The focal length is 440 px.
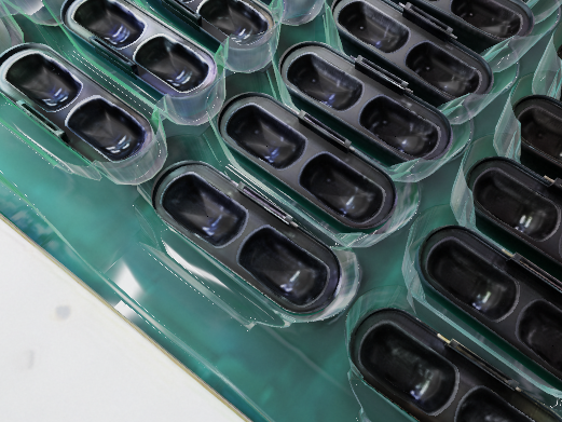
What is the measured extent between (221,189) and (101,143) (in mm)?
47

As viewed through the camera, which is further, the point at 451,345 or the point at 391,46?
the point at 391,46

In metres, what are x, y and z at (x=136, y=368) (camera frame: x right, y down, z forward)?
(-0.041, 0.045, 0.126)

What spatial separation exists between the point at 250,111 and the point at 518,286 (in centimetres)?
10.2

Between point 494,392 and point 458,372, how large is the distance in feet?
0.034

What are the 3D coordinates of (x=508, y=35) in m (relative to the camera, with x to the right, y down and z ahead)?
(0.088, -0.068, 0.169)

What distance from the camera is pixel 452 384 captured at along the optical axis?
0.386 feet

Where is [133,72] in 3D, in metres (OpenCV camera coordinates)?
(-0.050, -0.047, 0.156)

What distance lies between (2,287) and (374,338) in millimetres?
112

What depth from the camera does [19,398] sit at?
12.4 cm

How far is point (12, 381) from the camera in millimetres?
126

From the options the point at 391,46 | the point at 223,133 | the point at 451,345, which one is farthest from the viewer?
the point at 391,46

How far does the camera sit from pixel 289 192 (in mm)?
143

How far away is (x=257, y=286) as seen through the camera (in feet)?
0.422

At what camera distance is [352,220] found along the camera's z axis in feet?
0.445

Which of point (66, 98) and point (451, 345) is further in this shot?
point (66, 98)

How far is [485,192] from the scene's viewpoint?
5.67 inches

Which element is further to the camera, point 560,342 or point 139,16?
point 139,16

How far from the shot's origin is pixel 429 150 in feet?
0.478

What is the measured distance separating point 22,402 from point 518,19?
8.28 inches

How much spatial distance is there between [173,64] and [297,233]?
0.269 ft

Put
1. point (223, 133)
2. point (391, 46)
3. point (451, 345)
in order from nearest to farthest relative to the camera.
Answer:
point (451, 345), point (223, 133), point (391, 46)

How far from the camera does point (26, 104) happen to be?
5.87 inches
